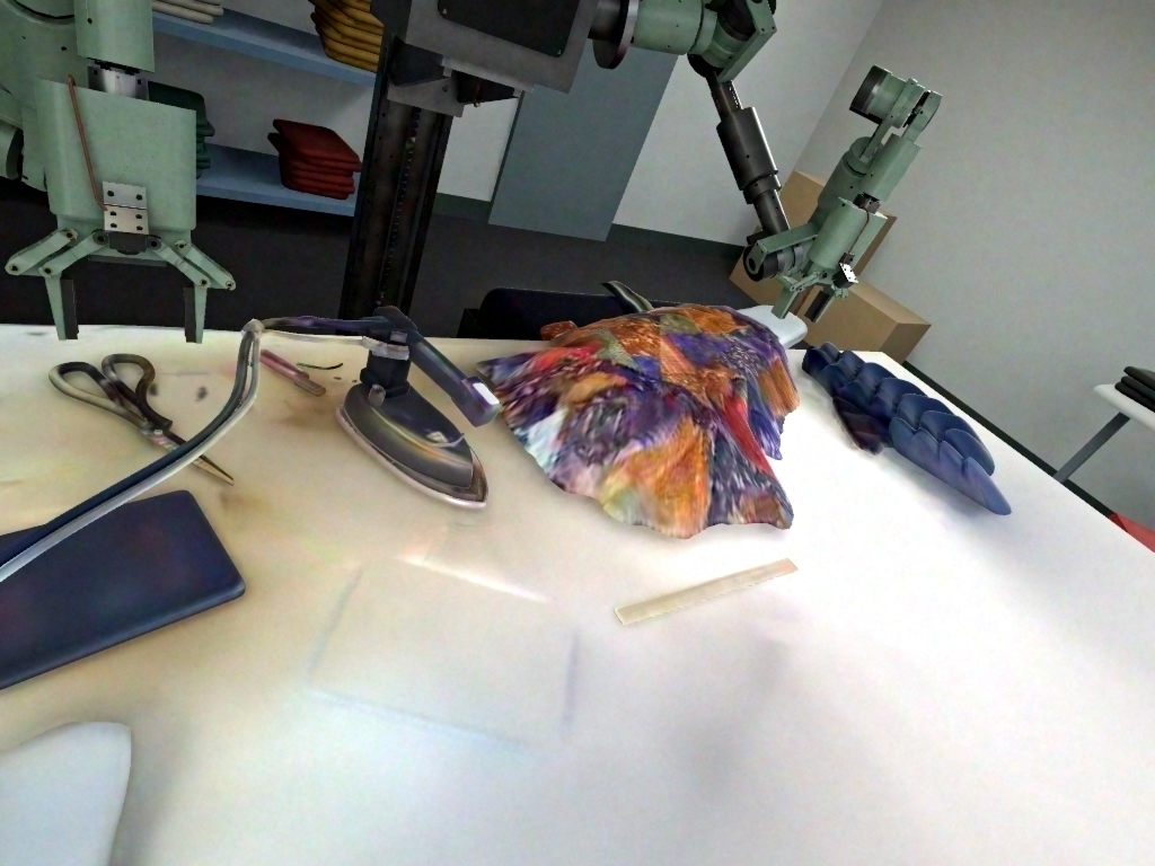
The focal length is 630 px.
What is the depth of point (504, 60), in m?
0.926
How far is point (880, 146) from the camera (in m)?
0.967
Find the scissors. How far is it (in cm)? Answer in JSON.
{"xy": [112, 383], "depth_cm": 64.2}
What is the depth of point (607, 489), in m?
0.765
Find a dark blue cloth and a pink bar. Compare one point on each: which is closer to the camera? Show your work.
Dark blue cloth: pixel (957, 475), depth ~ 116.1 cm
Pink bar: pixel (288, 368), depth ~ 76.0 cm
Compare the depths: 76.0 < 116.1
Closer: pink bar
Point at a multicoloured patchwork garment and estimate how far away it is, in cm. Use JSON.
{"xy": [615, 427], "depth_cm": 80.4}
